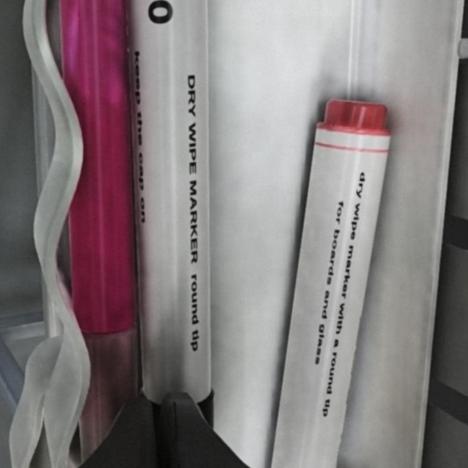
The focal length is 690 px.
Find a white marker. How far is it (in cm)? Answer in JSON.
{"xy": [341, 218], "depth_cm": 15.7}
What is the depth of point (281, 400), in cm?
17.5
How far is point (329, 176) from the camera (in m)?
0.157
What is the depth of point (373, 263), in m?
0.170
